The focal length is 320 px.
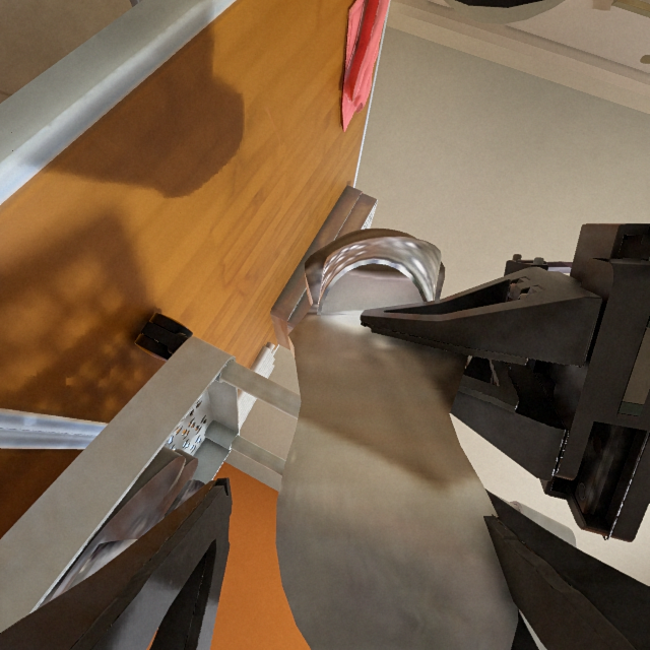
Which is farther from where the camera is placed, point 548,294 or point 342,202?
point 342,202

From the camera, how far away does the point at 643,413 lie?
9.2cm

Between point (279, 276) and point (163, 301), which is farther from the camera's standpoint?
point (279, 276)

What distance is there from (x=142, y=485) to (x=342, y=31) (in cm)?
45.1

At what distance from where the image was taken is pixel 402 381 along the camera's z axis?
9.8 cm

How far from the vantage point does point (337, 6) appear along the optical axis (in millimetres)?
307

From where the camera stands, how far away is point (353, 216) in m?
0.626

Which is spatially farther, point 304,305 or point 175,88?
point 304,305

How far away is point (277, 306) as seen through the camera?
54.7 centimetres

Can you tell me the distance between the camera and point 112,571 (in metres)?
0.052

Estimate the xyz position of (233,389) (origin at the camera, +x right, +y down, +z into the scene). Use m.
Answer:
(-0.081, 0.056, 0.282)

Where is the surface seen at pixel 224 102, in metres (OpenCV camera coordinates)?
(-0.069, -0.154, 0.223)

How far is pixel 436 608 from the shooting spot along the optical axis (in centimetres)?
5.3

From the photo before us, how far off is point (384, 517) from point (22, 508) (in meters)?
0.277

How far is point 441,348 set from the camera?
0.119 metres

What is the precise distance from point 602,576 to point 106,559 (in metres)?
0.209

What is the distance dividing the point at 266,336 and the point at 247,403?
5.53 inches
